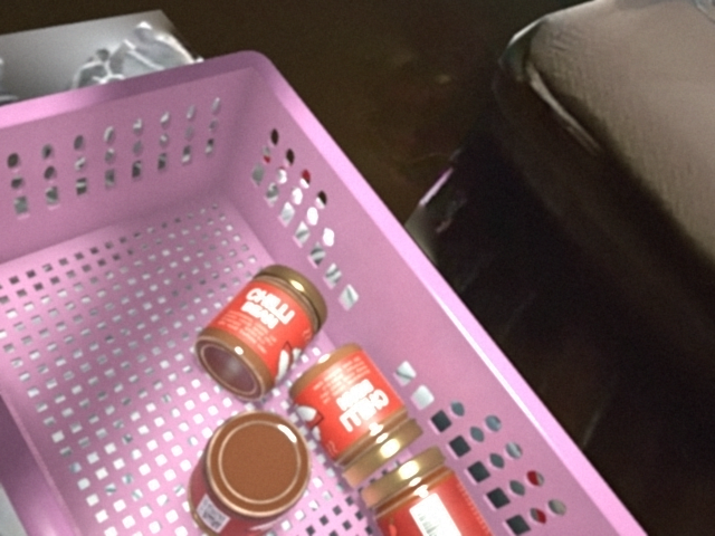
### Find the depth of pixel 237,284.
around 402 millimetres

### Find the depth of the red jar at pixel 280,317.
around 345 millimetres

### Find the depth of the pink plastic basket at pixel 394,287.
around 345 millimetres

### Find the depth of pixel 445,381.
around 341 millimetres

